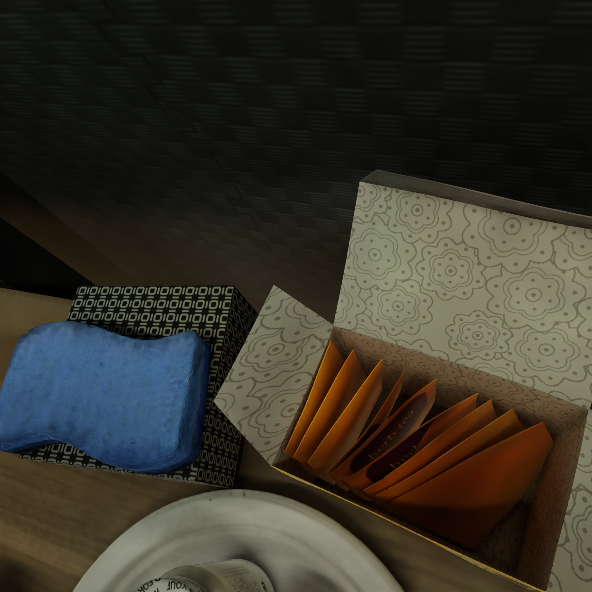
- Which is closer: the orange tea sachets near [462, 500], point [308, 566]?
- The orange tea sachets near [462, 500]
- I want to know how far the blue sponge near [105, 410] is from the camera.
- 237 mm
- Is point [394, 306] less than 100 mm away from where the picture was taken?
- No
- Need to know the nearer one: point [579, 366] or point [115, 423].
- Point [579, 366]
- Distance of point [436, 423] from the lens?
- 205 mm
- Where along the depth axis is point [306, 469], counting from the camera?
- 239 mm
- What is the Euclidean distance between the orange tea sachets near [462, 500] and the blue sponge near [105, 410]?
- 175 mm
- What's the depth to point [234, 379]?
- 199 mm
